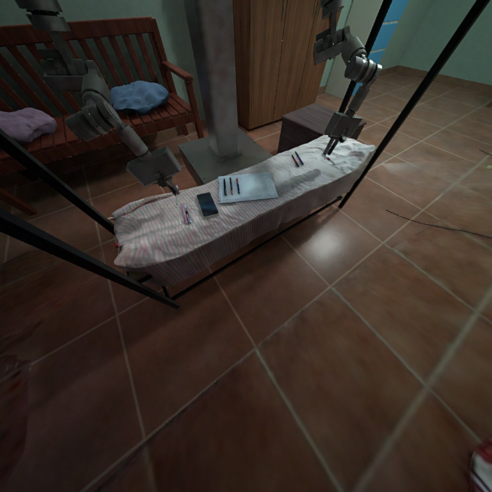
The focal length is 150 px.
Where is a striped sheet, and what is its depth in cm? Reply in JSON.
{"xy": [152, 232], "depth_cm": 67.8}
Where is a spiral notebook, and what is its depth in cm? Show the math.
Pixel: (259, 184)
Edge pixels: (218, 190), (274, 184)
Size in the image = sqrt((274 - 218)^2 + (190 - 184)^2) = 56 px
True size: about 30.0 cm
Depth = focal length * true size / size in the image = 150 * 30.0 / 56 = 80.4 cm
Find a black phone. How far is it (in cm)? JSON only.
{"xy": [204, 200], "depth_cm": 77.2}
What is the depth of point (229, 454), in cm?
65.7
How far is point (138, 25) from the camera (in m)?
1.297
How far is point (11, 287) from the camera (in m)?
1.028
